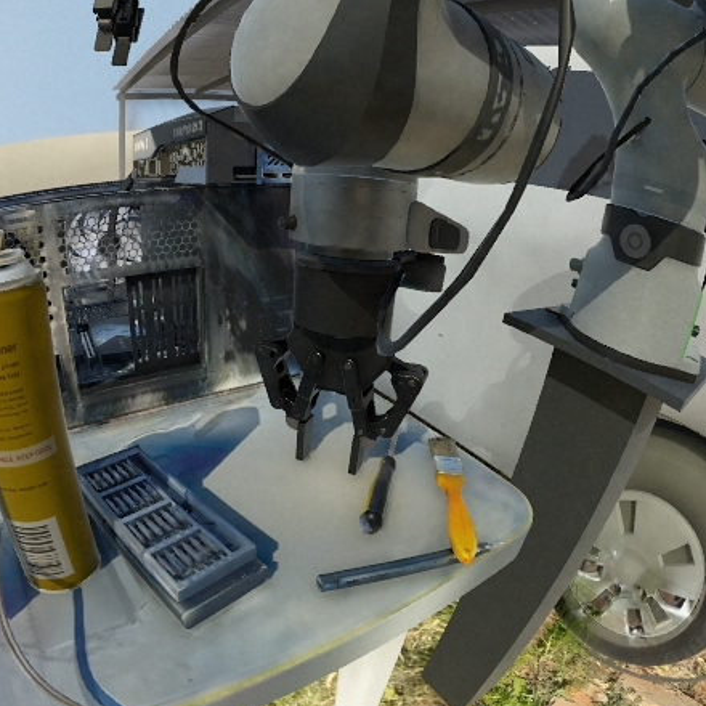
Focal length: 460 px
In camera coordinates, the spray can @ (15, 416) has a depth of 17.6 cm.
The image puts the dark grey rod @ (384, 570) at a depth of 26.8 cm.
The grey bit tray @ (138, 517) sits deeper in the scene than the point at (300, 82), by 11.9 cm.
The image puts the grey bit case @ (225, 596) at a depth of 23.0 cm.
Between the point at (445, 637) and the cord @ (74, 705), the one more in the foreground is the cord @ (74, 705).
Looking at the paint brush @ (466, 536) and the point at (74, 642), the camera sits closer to the point at (74, 642).
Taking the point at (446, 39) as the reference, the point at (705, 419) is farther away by 51.8 cm.
